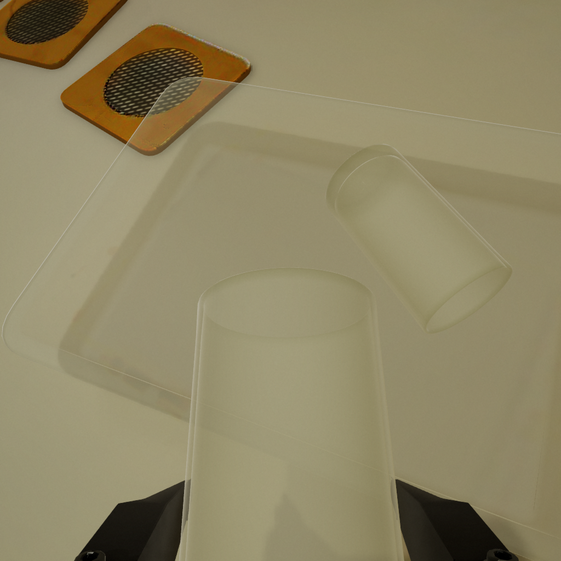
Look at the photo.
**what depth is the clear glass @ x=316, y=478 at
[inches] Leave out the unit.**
4.5

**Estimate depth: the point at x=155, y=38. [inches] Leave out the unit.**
19.8

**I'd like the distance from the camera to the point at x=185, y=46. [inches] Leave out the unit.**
19.3

